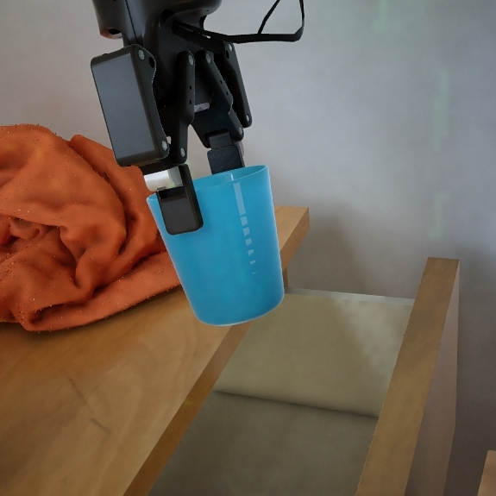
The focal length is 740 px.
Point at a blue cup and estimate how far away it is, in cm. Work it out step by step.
Pixel: (241, 235)
Edges: (173, 266), (276, 232)
Size in the image = √((276 − 173)² + (266 − 232)²) = 108 px
Real size ≈ 6.5 cm
Distance from the camera = focal length × real size / size in the image = 740 × 6.5 / 108 = 44.5 cm
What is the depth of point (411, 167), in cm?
72.3
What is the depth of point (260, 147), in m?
0.778
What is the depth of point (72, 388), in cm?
52.1
